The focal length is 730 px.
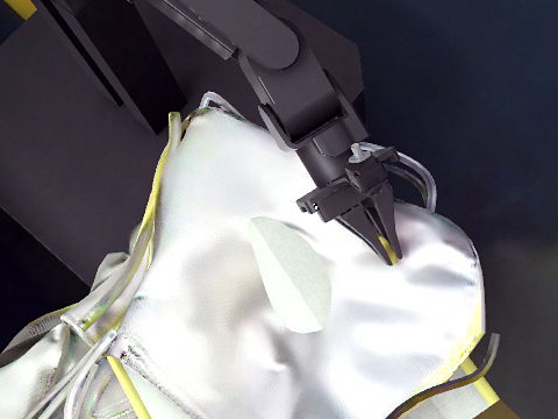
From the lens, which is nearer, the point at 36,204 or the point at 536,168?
the point at 36,204

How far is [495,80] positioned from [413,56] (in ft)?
0.58

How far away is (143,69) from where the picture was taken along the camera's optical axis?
3.652 ft

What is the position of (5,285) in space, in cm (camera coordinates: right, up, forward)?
(-54.6, -15.2, 146.7)

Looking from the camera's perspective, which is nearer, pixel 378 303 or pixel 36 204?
pixel 378 303

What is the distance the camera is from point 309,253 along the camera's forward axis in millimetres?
770

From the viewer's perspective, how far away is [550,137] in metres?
1.41

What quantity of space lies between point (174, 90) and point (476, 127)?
60.7cm

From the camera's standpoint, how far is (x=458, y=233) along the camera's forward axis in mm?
702

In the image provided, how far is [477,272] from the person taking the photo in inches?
26.63

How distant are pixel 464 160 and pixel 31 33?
858mm

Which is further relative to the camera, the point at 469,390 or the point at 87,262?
the point at 87,262

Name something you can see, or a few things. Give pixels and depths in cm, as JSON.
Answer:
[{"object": "grey bag", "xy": [288, 288], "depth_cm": 75.5}]

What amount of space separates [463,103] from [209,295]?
2.899 ft

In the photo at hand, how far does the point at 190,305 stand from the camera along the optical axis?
0.75 meters

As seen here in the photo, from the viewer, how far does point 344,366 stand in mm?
700

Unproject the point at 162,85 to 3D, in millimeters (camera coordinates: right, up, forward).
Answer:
(-188, 200, 1178)

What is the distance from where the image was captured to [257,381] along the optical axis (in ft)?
2.40
